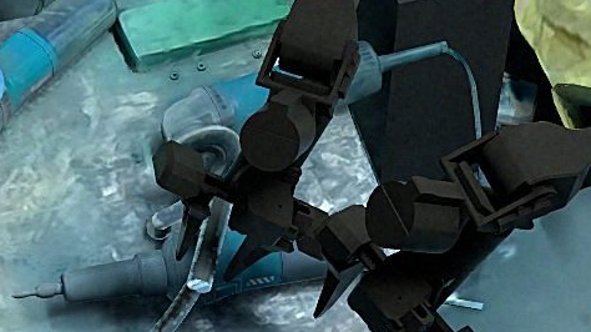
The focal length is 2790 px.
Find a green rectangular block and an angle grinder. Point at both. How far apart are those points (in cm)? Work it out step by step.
Green rectangular block: at (201, 26), depth ≈ 299.9 cm
Angle grinder: at (80, 14), depth ≈ 296.5 cm
Gap across the image ≈ 12.9 cm
Depth gap = 299.9 - 296.5 = 3.4 cm
Distance = √(gap across the image² + depth gap²) = √(12.9² + 3.4²) = 13.3 cm
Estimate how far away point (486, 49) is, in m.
3.180
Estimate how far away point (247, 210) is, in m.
2.579
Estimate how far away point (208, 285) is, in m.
2.675
